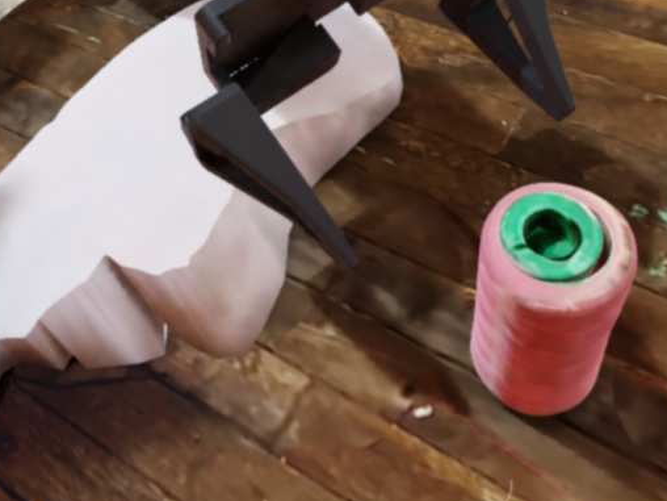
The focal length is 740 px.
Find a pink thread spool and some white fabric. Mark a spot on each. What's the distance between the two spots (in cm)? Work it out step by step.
Pink thread spool: pixel (533, 334), depth ≈ 23.5 cm
White fabric: pixel (105, 170), depth ≈ 36.4 cm
Difference in the image plane ≈ 18.1 cm
Depth difference = 36.4 − 23.5 = 12.9 cm
Straight-line distance = √(difference in the image plane² + depth difference²) = √(18.1² + 12.9²) = 22.2 cm
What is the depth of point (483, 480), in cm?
29.4
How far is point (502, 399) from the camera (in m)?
0.300
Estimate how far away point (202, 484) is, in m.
0.311
